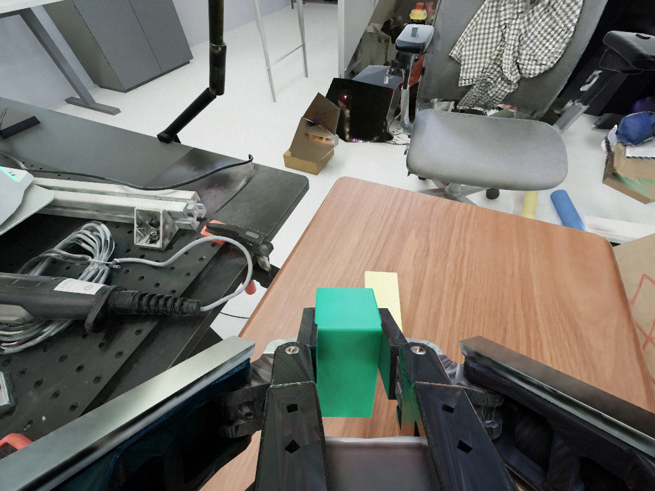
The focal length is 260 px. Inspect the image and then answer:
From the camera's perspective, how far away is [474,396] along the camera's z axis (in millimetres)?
75

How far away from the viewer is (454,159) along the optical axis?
80.5cm

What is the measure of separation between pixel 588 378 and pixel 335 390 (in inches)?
9.33

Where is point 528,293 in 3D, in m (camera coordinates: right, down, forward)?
(0.205, 0.049, 0.267)

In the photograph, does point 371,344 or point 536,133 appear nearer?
point 371,344

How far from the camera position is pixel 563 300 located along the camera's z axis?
0.857ft

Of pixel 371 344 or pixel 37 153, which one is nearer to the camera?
pixel 371 344

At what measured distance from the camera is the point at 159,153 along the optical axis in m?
0.513

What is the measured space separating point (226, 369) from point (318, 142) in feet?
4.816

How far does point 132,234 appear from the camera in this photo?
0.369m

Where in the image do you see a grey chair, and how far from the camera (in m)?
(475, 34), 0.881 m

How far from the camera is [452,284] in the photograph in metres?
0.277

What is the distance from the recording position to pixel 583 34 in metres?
0.784

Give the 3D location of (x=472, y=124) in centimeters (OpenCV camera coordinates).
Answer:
(49.5, -41.2, 89.6)

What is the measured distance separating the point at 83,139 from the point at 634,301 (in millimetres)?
942

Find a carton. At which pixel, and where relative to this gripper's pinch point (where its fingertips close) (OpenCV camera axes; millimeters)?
(320, 112), offset (-44, -749, 1263)

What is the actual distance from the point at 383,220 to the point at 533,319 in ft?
0.603

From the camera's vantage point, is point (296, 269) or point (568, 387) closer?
point (568, 387)

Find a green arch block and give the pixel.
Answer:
(344, 394)

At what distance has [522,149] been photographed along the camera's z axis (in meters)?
0.778

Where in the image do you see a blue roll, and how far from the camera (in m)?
(571, 220), 1.224 m
